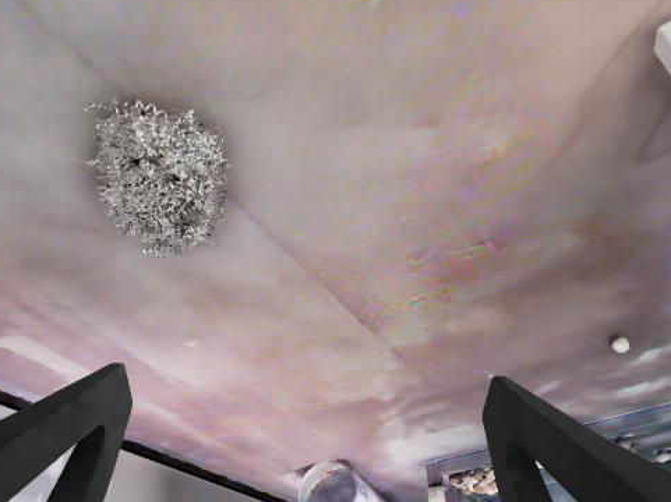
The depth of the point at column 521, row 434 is 9.6 cm.
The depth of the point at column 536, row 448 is 9.0 cm.
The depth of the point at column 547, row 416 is 8.9 cm.
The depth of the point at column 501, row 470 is 10.4 cm.
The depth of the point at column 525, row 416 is 9.5 cm.
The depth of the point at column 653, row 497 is 6.3 cm.
